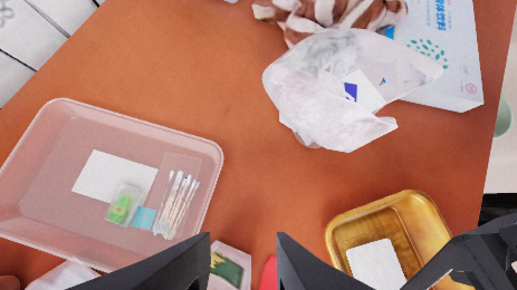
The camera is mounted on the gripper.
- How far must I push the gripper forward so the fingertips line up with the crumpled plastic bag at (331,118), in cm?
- 16.0 cm
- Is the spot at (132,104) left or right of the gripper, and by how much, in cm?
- left by 18.9 cm
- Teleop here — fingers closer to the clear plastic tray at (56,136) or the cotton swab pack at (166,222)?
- the cotton swab pack
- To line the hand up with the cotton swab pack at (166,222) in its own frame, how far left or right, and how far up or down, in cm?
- left by 11.0 cm, down by 9.6 cm
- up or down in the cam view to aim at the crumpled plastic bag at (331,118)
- up
